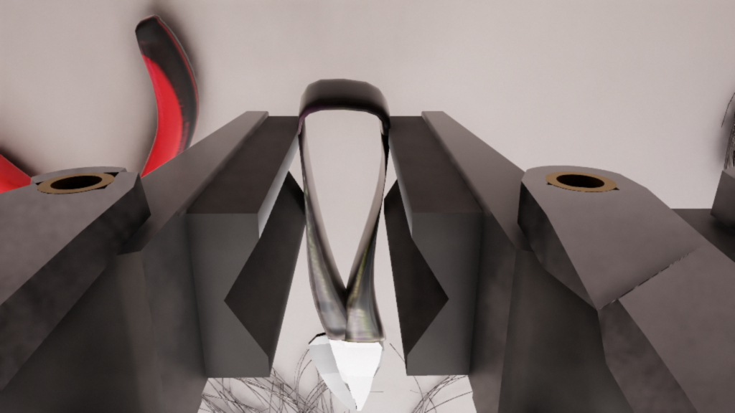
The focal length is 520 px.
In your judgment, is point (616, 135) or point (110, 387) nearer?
point (110, 387)

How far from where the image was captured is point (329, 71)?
0.16 m

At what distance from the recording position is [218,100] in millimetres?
160

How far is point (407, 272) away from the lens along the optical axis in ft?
0.25

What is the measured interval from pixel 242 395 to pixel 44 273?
0.738 ft

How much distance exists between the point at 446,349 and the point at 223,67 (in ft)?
0.40

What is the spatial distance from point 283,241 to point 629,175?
0.457 feet

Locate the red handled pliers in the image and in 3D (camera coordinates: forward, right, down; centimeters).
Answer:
[149, 31], at (13.7, -5.7, -4.6)

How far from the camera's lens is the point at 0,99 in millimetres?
159

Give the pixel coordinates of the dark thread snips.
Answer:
(362,328)

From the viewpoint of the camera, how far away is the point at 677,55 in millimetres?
156

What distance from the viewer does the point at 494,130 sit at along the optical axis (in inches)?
6.62

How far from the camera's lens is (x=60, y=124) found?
0.16 m

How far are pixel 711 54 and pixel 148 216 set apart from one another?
17.0 centimetres

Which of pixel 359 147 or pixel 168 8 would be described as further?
pixel 359 147

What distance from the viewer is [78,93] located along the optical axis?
15.8 cm

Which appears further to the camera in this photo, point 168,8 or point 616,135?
point 616,135

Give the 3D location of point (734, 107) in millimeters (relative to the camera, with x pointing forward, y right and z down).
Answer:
(166, 116, -31)

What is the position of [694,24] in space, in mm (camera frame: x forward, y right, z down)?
(151, 95, -53)
